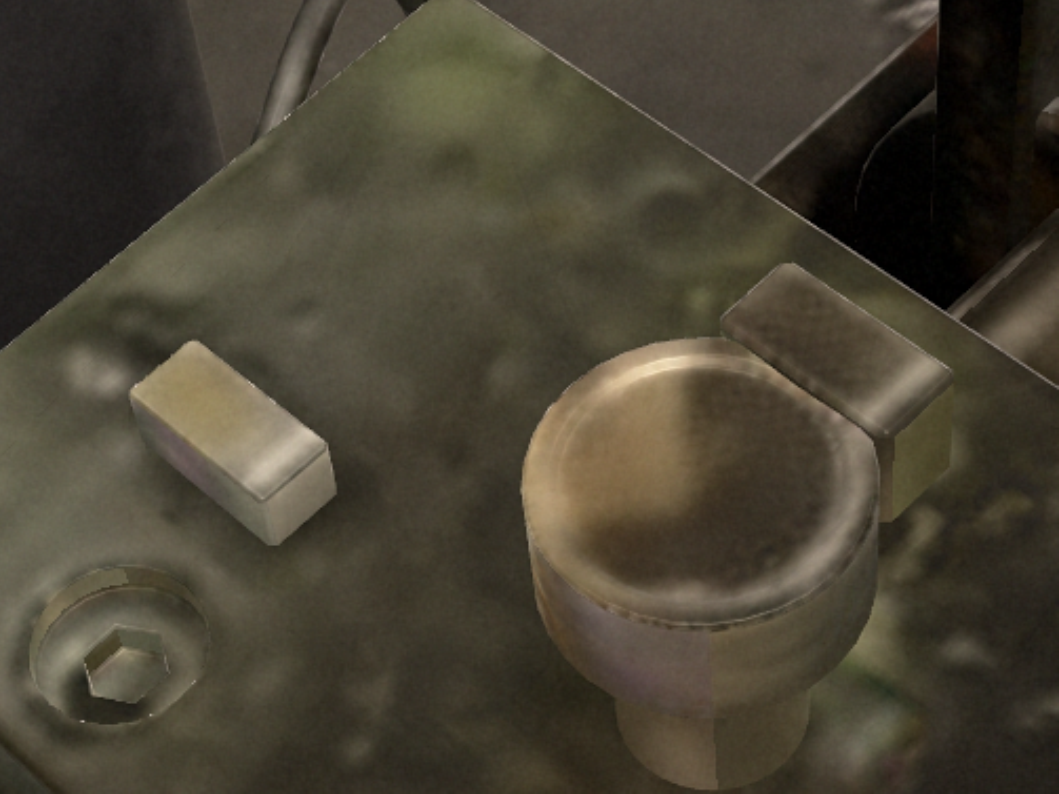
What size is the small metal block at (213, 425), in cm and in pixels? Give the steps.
True size ≈ 2.0 cm
Opposite edges: (150, 373), (317, 511)
Size in the image = sqrt((317 - 150)^2 + (511 - 373)^2) = 217 px
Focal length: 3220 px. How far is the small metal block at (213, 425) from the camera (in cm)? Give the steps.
Depth = focal length * true size / size in the image = 3220 * 2.0 / 217 = 29.7 cm
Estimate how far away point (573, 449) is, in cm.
25.9
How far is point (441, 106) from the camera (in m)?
0.329
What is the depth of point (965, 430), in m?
0.296
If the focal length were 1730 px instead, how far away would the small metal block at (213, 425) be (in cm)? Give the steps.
Depth = focal length * true size / size in the image = 1730 * 2.0 / 217 = 15.9 cm
